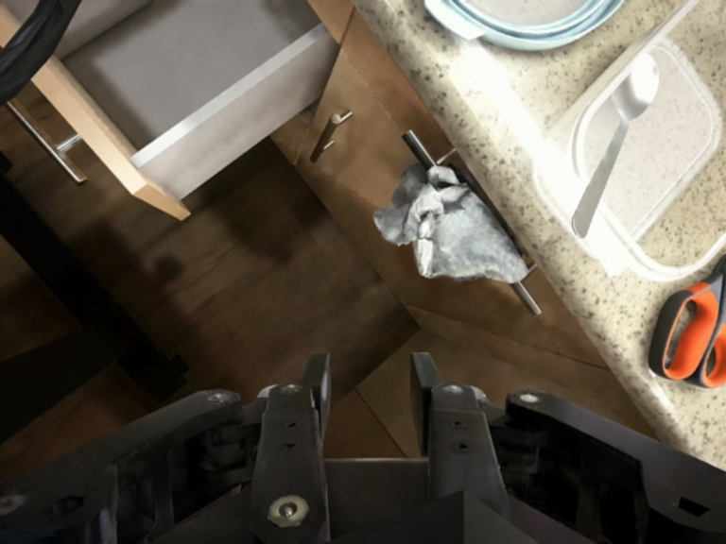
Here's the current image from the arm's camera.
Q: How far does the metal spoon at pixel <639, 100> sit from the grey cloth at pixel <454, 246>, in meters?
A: 0.175 meters
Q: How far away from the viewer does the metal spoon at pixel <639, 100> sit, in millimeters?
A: 322 millimeters
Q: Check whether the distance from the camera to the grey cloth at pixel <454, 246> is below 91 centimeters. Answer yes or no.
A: yes
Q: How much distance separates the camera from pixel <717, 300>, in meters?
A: 0.336 meters
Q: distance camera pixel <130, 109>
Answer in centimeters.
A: 61.6 centimeters
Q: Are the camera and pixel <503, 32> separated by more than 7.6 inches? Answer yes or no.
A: yes
